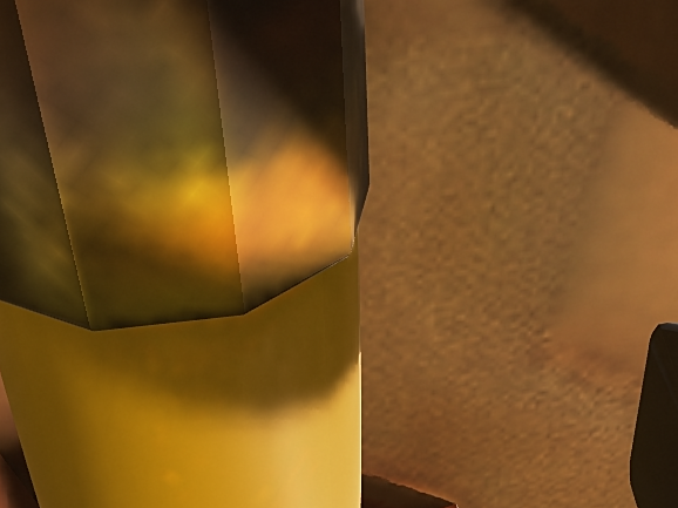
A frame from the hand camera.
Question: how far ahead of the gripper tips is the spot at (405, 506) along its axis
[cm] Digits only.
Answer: 6.0

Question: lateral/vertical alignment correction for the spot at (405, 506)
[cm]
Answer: right: 1.7; down: 5.5

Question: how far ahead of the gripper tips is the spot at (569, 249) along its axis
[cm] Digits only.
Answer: 5.3

